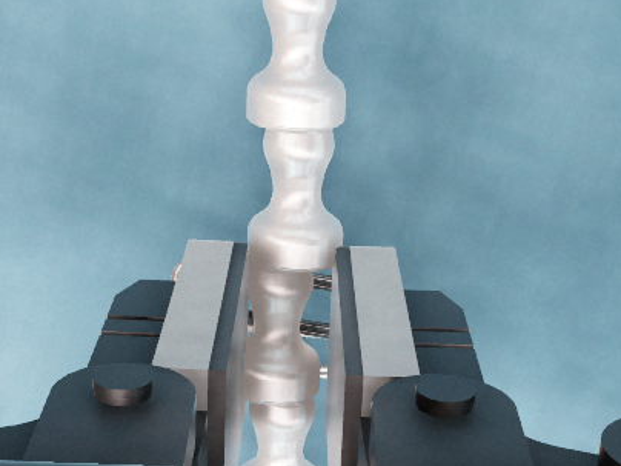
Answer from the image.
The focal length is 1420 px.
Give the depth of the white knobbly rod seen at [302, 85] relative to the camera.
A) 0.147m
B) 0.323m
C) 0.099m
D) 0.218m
A
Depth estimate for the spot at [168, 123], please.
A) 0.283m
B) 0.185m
B
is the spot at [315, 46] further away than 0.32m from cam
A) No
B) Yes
A
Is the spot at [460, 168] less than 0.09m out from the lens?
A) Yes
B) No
B
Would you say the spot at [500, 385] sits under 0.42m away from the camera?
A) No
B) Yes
B
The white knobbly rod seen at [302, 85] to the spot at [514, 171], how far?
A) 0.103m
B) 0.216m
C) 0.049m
C
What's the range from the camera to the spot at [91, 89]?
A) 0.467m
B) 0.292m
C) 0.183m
C
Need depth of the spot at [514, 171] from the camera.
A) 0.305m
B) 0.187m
B
